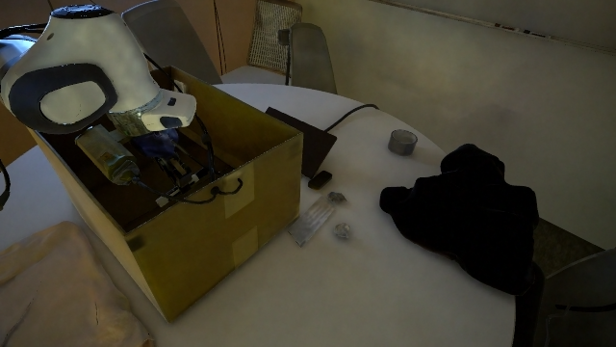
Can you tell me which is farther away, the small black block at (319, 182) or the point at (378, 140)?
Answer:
the point at (378, 140)
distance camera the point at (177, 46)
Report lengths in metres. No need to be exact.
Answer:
1.49 m
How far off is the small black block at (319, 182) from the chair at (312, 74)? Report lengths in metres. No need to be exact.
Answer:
0.89 m
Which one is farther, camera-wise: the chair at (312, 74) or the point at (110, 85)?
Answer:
the chair at (312, 74)
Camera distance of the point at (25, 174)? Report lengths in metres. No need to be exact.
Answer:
0.84 m
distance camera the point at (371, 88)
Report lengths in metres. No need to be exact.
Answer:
2.32 m
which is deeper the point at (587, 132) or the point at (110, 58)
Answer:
the point at (587, 132)
